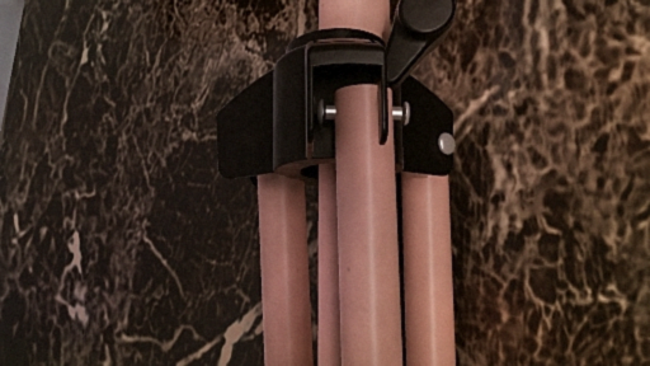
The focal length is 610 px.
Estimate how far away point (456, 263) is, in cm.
17.6
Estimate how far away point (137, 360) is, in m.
0.25
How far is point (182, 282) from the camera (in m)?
0.24
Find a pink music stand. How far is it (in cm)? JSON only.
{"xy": [334, 73], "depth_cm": 14.1}
